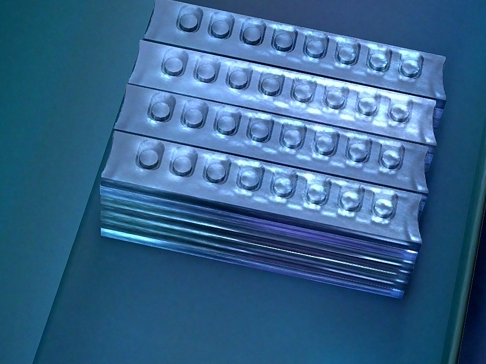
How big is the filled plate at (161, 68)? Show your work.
Physical span ≈ 18.4 cm
Edge pixels: (136, 58), (432, 127)
Span in pixels = √((432 − 136)² + (127 − 58)²) = 304 px
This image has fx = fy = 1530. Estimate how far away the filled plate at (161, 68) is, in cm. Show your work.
Depth = focal length × physical span ÷ span in pixels = 1530 × 18.4 ÷ 304 = 92.6 cm
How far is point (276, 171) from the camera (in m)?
0.90
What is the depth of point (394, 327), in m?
0.93
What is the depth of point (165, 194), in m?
0.88
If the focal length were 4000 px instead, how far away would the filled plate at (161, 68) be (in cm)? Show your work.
Depth = focal length × physical span ÷ span in pixels = 4000 × 18.4 ÷ 304 = 242.1 cm
